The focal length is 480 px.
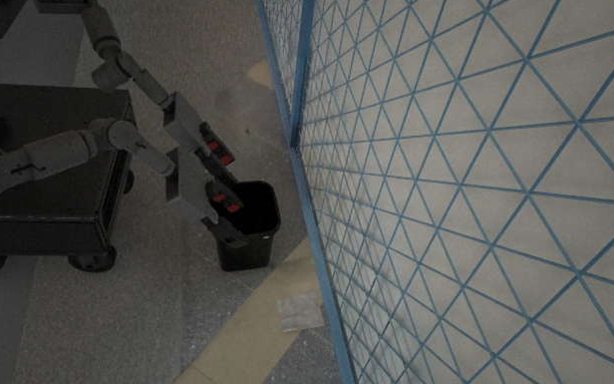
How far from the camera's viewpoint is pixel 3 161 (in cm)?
89.4

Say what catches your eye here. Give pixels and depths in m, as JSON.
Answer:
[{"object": "grey cloth", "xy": [298, 315], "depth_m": 1.528}]

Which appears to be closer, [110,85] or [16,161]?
[16,161]

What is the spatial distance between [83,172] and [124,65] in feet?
1.020

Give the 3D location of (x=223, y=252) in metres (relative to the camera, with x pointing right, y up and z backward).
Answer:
(-0.264, -0.191, -1.498)

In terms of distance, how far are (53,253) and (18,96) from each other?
20.39 inches

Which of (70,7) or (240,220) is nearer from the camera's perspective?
(70,7)

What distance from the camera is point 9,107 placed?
1422mm

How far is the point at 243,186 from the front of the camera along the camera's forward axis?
157.1 centimetres

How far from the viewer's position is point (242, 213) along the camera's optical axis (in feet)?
5.467

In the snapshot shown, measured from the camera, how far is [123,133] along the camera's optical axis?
41.44 inches

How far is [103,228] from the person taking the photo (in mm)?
1292

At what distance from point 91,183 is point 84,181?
2.0 centimetres

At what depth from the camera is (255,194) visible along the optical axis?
63.52 inches

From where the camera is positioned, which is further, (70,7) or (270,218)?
(270,218)

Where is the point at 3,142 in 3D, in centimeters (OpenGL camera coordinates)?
(-84.9, 13.9, -132.9)

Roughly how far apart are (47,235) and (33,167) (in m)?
0.368

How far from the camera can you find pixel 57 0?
1.264 meters
